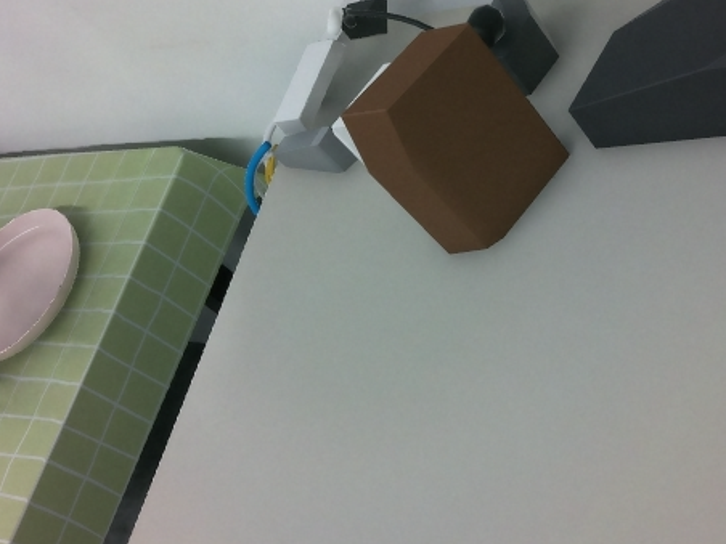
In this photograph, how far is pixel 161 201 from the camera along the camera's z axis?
3.942 ft

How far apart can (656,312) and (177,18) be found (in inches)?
23.73

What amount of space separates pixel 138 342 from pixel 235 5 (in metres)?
0.347

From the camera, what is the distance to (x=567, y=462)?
2.263 ft

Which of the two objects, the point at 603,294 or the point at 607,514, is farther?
the point at 603,294

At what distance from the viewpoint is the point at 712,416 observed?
2.144 feet

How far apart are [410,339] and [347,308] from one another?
2.69 inches

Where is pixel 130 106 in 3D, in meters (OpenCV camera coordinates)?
(-0.260, -0.185, 1.322)

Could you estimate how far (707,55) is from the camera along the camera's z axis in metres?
0.697

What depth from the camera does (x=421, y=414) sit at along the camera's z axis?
769mm

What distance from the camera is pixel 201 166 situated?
48.54 inches

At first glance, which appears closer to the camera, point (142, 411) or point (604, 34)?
point (604, 34)

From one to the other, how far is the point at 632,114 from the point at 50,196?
0.780 meters

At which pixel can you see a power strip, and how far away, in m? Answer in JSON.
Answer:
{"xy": [304, 150], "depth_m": 0.926}

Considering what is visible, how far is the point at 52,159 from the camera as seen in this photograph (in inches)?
53.80

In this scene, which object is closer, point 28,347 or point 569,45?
point 569,45

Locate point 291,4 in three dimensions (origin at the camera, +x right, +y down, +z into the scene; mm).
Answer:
(-63, -235, 1035)

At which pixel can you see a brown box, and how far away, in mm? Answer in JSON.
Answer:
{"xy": [468, 174], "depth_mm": 762}

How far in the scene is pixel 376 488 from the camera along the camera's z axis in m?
0.759
